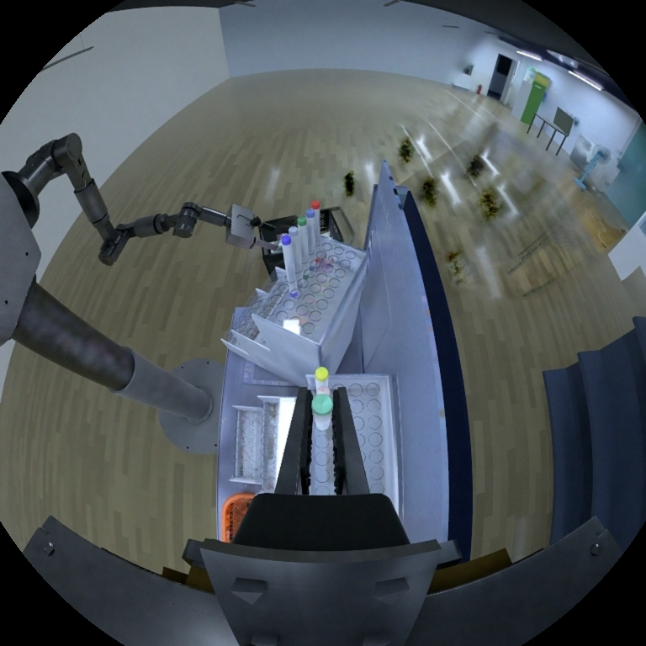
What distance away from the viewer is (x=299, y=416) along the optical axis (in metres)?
0.108

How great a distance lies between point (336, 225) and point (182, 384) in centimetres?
135.7

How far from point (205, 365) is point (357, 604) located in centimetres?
141.6

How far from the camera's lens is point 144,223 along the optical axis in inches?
26.01

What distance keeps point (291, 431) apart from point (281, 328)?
194mm

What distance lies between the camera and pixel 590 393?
932 mm

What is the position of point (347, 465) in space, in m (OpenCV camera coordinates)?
(0.009, 0.050, 0.081)

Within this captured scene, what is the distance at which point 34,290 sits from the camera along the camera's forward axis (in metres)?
0.295

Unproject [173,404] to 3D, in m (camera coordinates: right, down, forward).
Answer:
(-0.583, 0.317, 0.871)

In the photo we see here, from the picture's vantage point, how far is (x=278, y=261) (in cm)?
166.3

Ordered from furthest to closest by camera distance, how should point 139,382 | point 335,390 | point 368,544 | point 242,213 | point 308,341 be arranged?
point 242,213 → point 139,382 → point 308,341 → point 335,390 → point 368,544

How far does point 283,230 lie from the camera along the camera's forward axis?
184.4 cm

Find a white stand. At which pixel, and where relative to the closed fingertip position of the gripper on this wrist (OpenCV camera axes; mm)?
(316,330), offset (-7, -35, 151)

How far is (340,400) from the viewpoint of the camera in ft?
0.390

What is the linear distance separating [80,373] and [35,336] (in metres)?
0.193

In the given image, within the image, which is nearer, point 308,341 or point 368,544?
point 368,544

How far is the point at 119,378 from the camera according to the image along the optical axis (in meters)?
0.583

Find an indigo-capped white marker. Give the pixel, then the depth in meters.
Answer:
(285, 241), 0.258 meters

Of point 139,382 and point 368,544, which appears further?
point 139,382
